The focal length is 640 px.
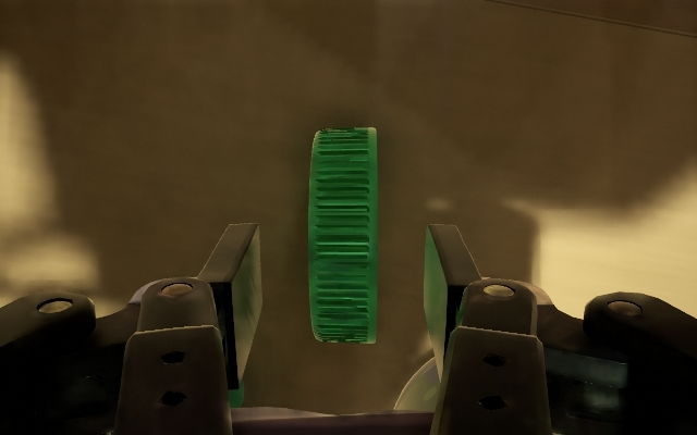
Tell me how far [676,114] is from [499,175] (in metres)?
0.057

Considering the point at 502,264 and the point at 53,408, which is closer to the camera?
the point at 53,408

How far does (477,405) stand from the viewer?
0.069 metres

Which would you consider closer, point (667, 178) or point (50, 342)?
point (50, 342)

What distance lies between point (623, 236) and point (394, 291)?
78 mm

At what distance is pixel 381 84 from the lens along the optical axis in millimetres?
199

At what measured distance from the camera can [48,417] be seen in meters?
0.101

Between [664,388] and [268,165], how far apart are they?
137mm

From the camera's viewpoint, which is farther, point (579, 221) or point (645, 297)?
point (579, 221)

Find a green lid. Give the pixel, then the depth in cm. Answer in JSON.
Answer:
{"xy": [346, 199], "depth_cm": 15.4}

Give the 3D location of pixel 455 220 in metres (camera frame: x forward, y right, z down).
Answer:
(0.211, 0.035, 0.001)

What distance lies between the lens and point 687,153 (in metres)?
0.203

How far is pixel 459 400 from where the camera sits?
6.9cm

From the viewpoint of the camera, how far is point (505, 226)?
0.212 metres

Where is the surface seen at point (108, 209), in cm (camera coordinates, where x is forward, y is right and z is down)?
(21.2, -8.0, -0.3)

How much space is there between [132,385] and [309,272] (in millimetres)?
84

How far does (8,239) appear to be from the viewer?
21.6cm

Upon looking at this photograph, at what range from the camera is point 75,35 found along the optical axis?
19.6cm
